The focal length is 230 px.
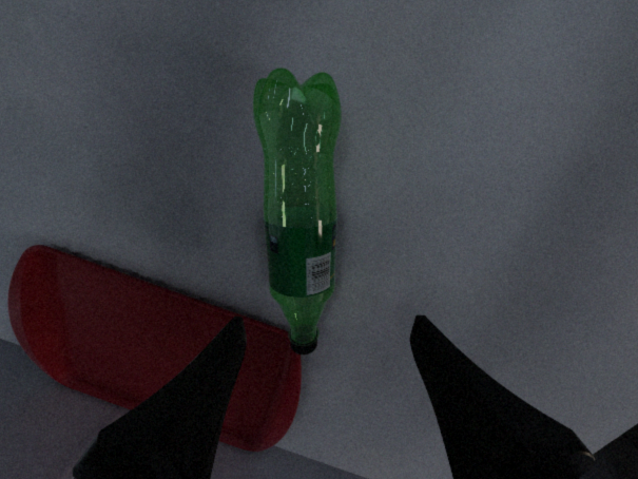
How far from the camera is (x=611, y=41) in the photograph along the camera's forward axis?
0.152 m

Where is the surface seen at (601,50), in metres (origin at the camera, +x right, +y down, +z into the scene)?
(0.193, -0.129, 0.154)

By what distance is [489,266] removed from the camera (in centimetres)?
21.9

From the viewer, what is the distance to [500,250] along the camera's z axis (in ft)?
0.695

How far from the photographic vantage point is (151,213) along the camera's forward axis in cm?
25.1

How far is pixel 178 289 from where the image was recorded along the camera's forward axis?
284 mm

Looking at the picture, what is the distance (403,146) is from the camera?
0.632 feet

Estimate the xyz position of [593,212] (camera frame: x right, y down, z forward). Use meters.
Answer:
(0.231, -0.023, 0.190)

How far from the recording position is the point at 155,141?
22.2 centimetres

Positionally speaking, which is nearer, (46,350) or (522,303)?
(522,303)

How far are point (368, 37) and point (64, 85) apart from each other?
0.905 ft

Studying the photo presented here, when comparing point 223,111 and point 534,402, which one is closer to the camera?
point 223,111

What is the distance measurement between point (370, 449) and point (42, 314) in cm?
50.3

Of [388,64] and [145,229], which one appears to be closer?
[388,64]

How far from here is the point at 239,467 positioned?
0.345 m

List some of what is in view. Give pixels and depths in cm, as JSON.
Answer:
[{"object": "green bottle", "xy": [300, 147], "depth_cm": 14.9}]

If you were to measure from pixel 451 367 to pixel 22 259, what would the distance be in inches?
17.51

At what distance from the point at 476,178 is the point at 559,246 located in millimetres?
101
